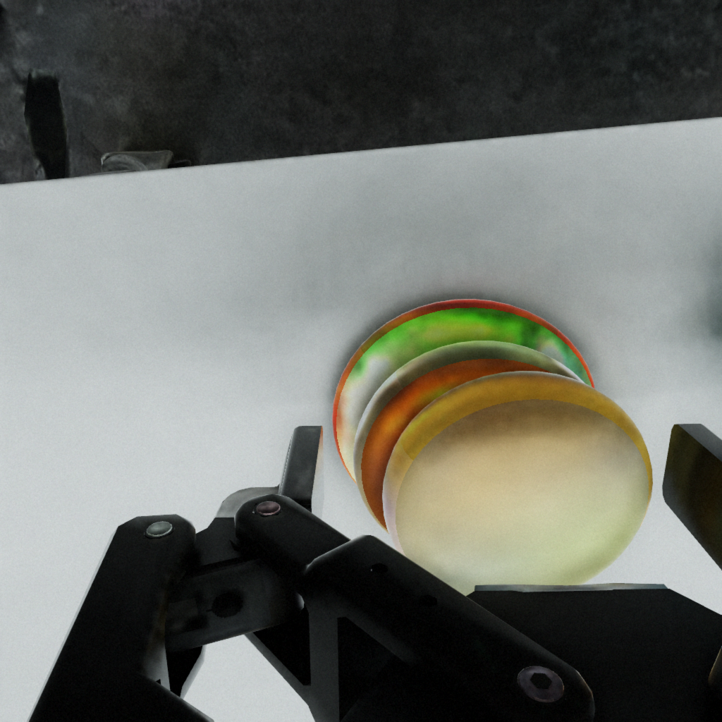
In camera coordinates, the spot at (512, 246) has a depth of 6.7 inches.
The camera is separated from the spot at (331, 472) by 7.7 inches.
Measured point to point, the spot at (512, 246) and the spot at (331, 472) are 3.3 inches apart.
